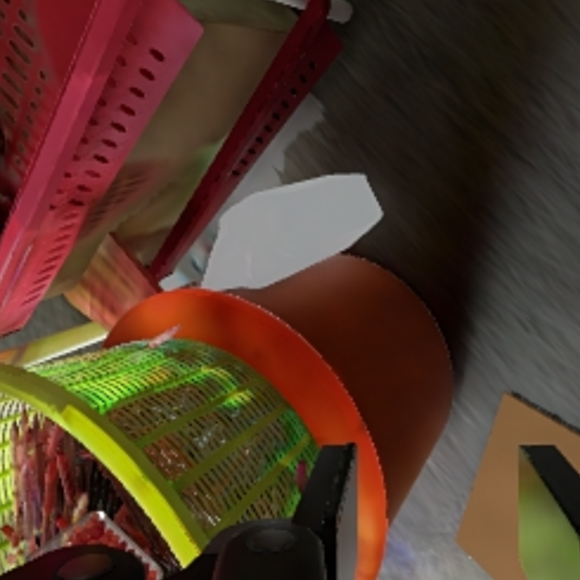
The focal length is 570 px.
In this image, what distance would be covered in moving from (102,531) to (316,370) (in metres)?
0.252

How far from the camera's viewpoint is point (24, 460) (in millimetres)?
617

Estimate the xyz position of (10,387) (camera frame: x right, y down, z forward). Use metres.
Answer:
(-0.179, 0.058, 0.434)

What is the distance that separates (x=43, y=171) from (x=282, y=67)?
25.2cm

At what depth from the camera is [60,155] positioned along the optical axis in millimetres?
477

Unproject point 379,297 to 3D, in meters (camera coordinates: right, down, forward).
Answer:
(0.112, 0.004, 0.672)

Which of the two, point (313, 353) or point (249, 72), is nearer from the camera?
point (313, 353)

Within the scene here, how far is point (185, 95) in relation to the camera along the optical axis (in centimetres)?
59.3

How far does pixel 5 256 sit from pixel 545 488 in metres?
0.555

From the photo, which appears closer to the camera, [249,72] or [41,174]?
[41,174]

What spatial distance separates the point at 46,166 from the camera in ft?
1.600

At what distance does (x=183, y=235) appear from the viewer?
756 mm

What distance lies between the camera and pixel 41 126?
2.100 ft

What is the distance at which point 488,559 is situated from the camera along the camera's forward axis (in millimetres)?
784

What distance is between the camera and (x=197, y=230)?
0.845 metres

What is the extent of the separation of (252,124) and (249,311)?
226 millimetres
